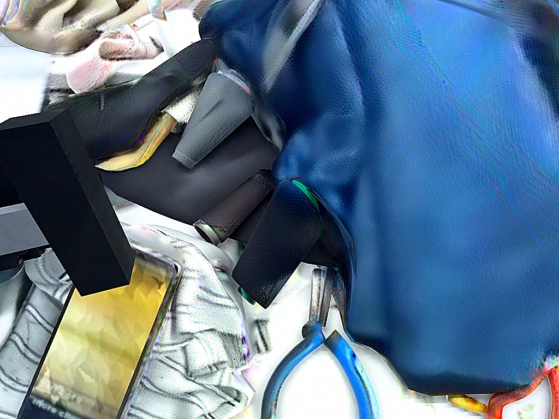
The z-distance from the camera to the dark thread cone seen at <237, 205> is 32.6 centimetres.
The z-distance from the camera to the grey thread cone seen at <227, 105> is 36.1 centimetres.
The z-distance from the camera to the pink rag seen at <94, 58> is 42.3 centimetres.
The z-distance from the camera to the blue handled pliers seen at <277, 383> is 27.2 centimetres.
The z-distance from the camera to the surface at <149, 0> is 37.5 centimetres.
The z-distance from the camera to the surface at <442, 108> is 25.3 centimetres.
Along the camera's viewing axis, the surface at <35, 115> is 14.8 centimetres out.
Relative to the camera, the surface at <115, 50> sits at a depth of 43.2 centimetres.
